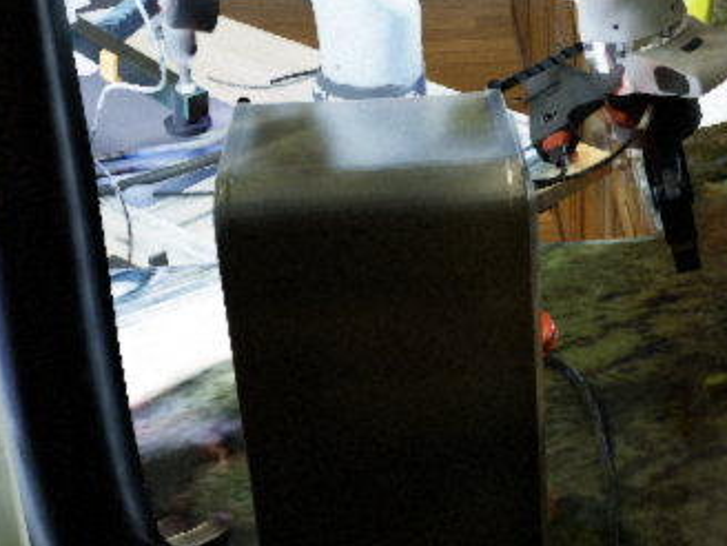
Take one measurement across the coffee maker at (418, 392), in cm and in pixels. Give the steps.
Physical span: about 17.8 cm
Edge pixels: (239, 405), (542, 384)
Span in pixels = sqrt((542 - 239)^2 + (405 - 384)^2) = 304 px
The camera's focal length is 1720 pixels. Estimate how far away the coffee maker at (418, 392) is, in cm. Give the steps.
Depth = focal length * physical span / span in pixels = 1720 * 17.8 / 304 = 100.7 cm
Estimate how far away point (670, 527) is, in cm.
128.7
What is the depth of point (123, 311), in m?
1.573
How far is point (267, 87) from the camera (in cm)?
229.1
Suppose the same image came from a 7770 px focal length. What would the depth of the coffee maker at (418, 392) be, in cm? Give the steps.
Depth = focal length * physical span / span in pixels = 7770 * 17.8 / 304 = 455.0 cm
